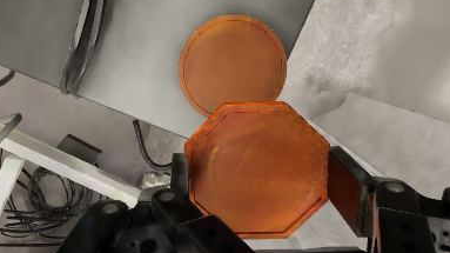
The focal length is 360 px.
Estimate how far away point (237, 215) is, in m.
0.16
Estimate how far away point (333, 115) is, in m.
1.00
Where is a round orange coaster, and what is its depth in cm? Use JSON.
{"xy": [222, 70], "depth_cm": 22.3}
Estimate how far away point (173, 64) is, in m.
0.23
